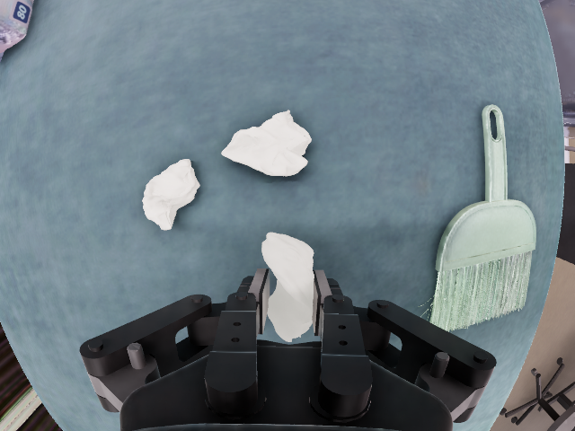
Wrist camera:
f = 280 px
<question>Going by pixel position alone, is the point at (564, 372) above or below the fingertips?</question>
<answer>In the camera image, the point at (564, 372) is below the fingertips.</answer>
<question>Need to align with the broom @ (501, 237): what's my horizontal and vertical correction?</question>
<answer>The in-plane displacement between the gripper axis and the broom @ (501, 237) amounts to 17.9 cm right and 1.8 cm up.</answer>
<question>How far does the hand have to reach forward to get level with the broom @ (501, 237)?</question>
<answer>The fingertips would draw even with the broom @ (501, 237) after a forward move of 4.0 cm.</answer>
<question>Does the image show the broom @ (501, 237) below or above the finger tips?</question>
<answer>In the image, the broom @ (501, 237) is above the finger tips.</answer>
